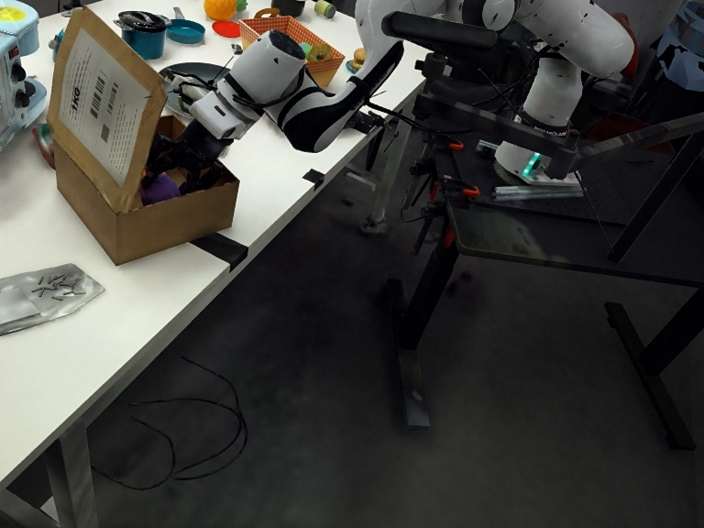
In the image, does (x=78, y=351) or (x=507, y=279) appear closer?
(x=78, y=351)

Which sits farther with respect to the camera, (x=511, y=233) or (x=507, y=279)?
(x=507, y=279)

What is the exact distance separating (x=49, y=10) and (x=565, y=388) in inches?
92.65

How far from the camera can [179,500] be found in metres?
1.494

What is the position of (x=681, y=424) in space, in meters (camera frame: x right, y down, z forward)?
(1.111, 0.542, 1.977)

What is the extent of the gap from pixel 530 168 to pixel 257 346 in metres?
1.017

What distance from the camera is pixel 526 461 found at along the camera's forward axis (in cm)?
182.5

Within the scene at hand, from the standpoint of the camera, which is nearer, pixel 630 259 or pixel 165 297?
pixel 165 297

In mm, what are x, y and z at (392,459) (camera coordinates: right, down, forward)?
(120, 574, 1720)

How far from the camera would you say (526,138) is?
0.871 metres

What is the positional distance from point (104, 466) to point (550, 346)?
5.171 ft

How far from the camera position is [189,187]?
3.448 feet

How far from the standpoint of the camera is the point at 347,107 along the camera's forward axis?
0.997m

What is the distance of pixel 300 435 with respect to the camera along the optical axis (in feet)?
5.597

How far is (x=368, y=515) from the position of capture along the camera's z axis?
158.0 cm

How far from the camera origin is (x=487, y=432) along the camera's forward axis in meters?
1.871

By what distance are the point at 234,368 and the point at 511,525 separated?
93.3cm
